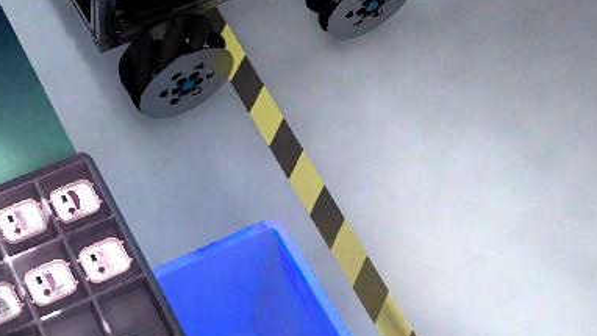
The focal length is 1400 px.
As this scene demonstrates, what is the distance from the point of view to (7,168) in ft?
4.774

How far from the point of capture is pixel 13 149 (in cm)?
146.7

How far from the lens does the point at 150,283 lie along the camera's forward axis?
4.565ft

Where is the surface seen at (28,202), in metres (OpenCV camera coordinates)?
(-0.278, 0.036, 1.430)

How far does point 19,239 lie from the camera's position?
1405mm

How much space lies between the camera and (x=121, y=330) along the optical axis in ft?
4.517

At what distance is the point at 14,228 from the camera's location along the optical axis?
4.639 feet

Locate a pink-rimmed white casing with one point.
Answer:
(64, 203)

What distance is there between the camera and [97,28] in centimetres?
215.2

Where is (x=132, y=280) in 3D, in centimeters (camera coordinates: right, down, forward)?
(-16.6, 11.2, 139.1)

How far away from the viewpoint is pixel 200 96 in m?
2.305
